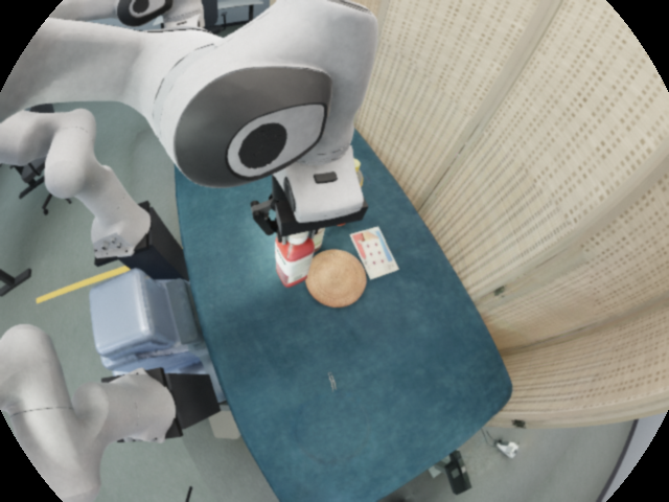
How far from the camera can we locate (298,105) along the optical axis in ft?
0.41

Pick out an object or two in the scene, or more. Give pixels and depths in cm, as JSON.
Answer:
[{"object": "round woven coaster", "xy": [342, 287], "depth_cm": 62.9}, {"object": "red juice bottle", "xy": [286, 265], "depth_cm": 44.5}]

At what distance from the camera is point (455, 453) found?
0.86 m

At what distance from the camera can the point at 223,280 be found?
0.59 m

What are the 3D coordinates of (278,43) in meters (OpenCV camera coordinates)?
(-0.031, -0.116, 0.107)

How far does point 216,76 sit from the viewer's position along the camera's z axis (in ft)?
0.32

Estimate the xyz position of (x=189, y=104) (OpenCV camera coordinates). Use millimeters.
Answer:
(-72, -73, 98)

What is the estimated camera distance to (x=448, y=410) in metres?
0.52

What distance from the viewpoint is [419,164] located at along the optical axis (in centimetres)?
96.4

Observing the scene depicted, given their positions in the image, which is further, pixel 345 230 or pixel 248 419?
pixel 345 230

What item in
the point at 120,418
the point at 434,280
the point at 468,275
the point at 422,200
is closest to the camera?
the point at 120,418

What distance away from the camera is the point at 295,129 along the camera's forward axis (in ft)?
0.46

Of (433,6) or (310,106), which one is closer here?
(310,106)

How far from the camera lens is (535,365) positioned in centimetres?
64.9

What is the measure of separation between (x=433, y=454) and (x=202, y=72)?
77.4 cm

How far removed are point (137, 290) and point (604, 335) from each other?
4.519 feet

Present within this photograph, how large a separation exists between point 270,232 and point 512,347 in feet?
3.75

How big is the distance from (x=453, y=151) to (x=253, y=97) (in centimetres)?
88.1
